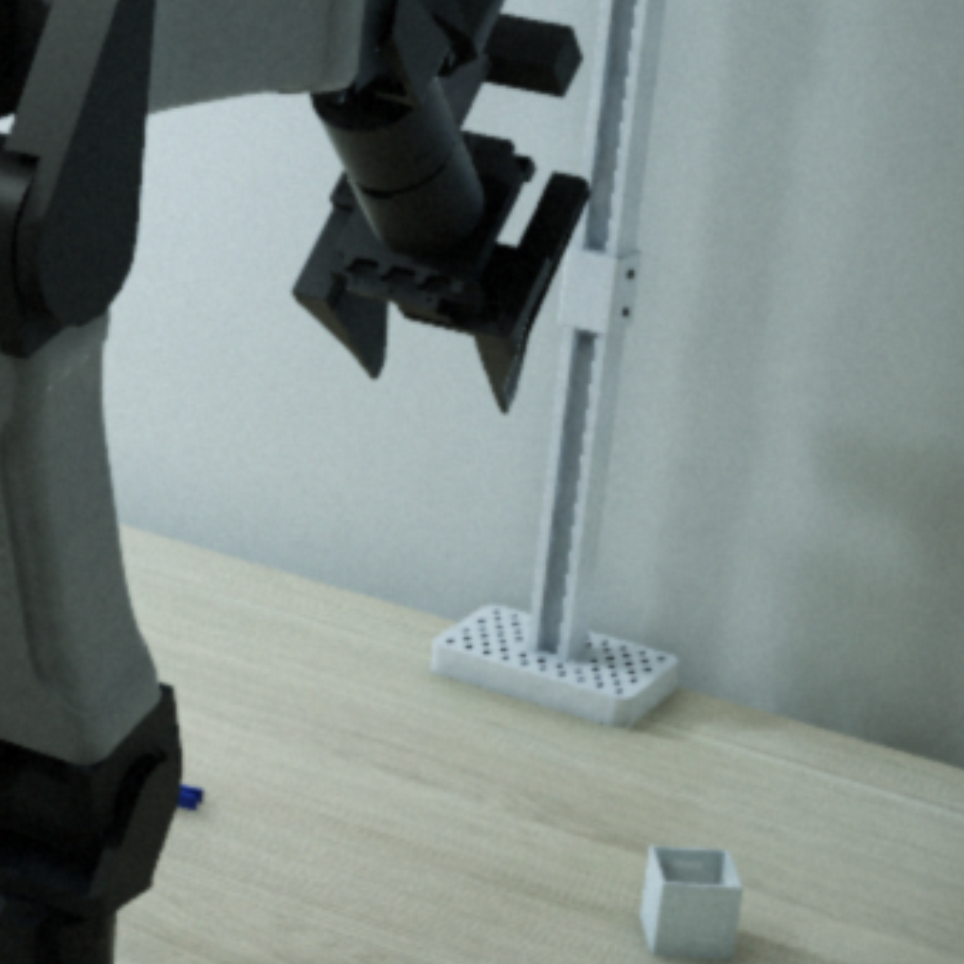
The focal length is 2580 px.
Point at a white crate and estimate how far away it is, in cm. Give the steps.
Position in the image: (698, 905)
Opposite edges: (688, 957), (694, 847)
Size in pixels = sqrt((694 - 688)**2 + (957 - 847)**2) = 110 px
Physical size ~ 5.5 cm
Depth = focal length * physical size / size in pixels = 2580 * 5.5 / 110 = 129.0 cm
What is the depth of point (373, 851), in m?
1.297
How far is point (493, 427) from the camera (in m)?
1.586
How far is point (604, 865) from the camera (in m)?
1.305
